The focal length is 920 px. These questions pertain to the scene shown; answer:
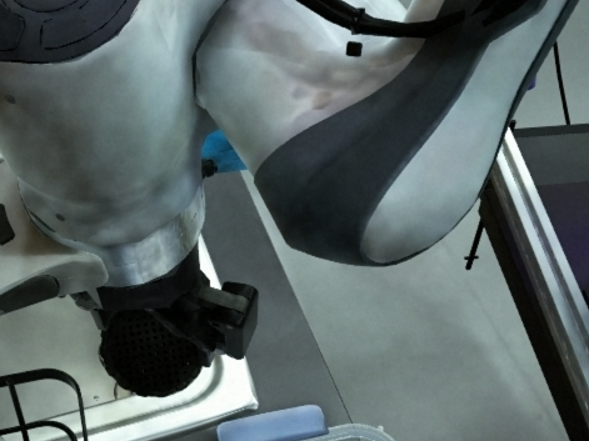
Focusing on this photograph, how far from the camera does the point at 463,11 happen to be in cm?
30.5

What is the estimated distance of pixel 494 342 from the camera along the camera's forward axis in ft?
5.96

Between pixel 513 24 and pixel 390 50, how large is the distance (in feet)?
0.14

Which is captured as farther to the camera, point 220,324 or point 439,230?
point 220,324

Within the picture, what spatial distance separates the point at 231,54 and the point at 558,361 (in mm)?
441

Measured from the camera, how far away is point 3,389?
0.85 meters

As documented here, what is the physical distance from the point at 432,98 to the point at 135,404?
0.45m

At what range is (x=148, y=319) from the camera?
2.099 ft

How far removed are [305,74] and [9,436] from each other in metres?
0.44

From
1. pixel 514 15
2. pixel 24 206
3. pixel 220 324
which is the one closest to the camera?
pixel 514 15

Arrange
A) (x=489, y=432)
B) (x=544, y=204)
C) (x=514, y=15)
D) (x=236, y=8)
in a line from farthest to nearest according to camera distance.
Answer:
1. (x=489, y=432)
2. (x=544, y=204)
3. (x=236, y=8)
4. (x=514, y=15)

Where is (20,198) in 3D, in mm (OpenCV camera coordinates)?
(-132, -11, 440)

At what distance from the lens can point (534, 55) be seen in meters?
0.34

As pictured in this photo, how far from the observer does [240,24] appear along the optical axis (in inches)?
14.45

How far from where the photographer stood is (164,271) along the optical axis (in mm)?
460

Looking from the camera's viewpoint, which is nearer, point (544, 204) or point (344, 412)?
point (344, 412)

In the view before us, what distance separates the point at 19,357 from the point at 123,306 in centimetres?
41.4

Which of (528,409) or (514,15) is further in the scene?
(528,409)

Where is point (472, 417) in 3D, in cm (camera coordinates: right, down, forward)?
(32.9, 36.6, 169.6)

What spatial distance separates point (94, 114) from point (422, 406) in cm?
145.7

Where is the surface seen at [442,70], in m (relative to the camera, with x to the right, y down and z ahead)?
(0.051, -0.052, 0.316)

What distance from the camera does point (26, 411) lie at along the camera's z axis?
834 mm

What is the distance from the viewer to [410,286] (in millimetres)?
1904
